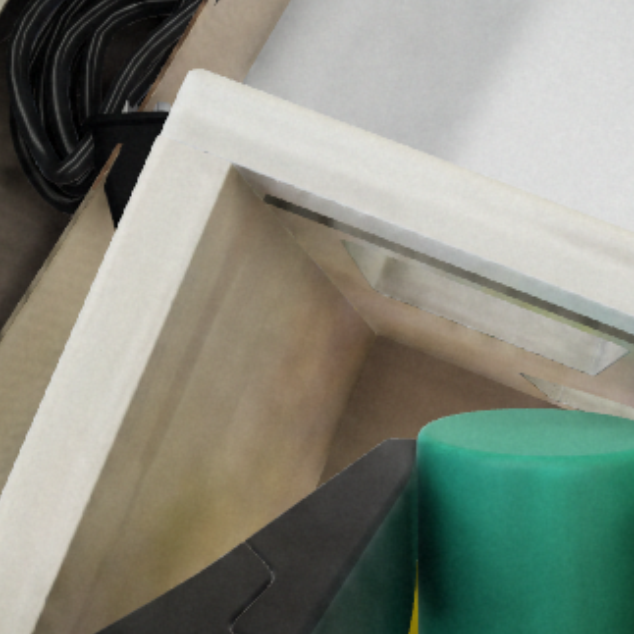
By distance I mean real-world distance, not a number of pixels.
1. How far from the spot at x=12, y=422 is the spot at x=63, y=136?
7.2 centimeters
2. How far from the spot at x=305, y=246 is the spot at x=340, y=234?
2.2 centimeters
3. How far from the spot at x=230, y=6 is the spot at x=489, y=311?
11.7 centimeters
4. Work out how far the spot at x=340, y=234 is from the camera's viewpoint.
11.0 centimeters
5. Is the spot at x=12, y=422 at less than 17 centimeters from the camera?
no
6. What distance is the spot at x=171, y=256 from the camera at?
9.5 centimeters
